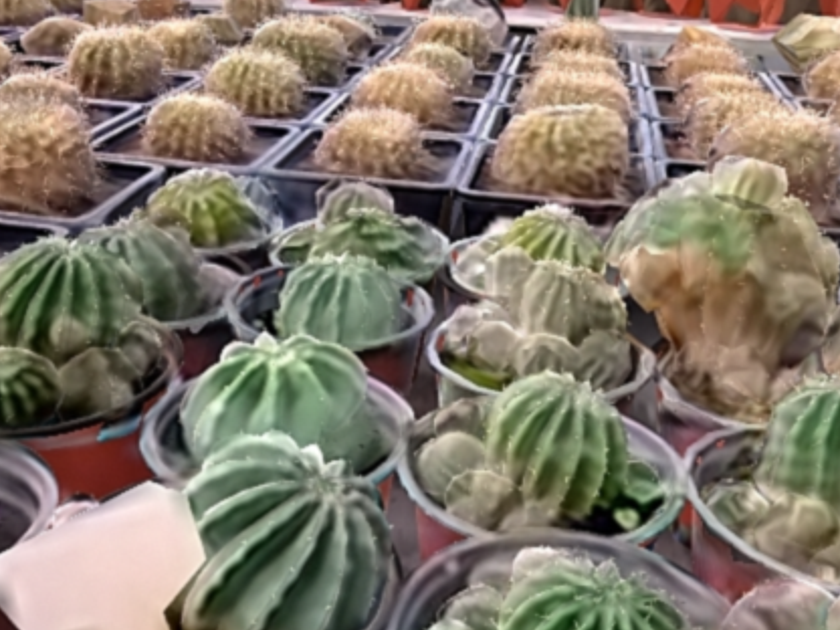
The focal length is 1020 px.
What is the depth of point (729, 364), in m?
0.51
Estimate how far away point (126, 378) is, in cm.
44.4
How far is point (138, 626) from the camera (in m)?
0.29
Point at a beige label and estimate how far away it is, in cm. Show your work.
Pixel: (124, 580)
Edge pixels: (2, 552), (185, 583)
Size in the image = √((185 − 2)² + (583 − 552)²) = 186 px
True size ≈ 5.3 cm
Distance = focal length × true size / size in the image = 1020 × 5.3 / 186 = 29.1 cm
